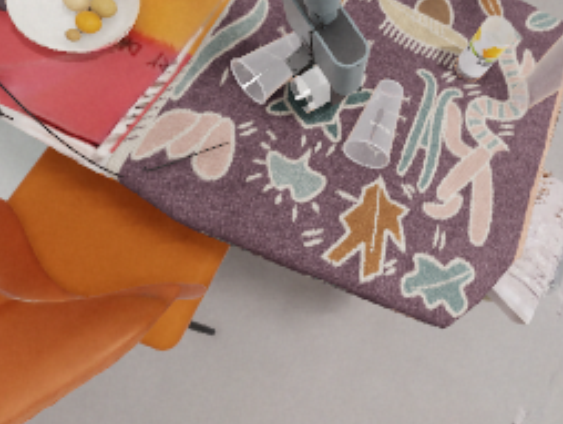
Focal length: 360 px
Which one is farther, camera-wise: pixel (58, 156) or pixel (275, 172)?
Pixel (58, 156).
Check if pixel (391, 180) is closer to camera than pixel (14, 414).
no
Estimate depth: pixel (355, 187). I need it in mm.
Approximately 591 millimeters.
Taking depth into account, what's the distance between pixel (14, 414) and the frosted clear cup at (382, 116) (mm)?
569 millimeters
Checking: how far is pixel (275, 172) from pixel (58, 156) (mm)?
Just about 537 millimeters.
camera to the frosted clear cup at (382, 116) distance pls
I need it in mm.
Somewhere near 544 millimeters.
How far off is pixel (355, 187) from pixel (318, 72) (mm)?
About 198 millimeters, straight-line.
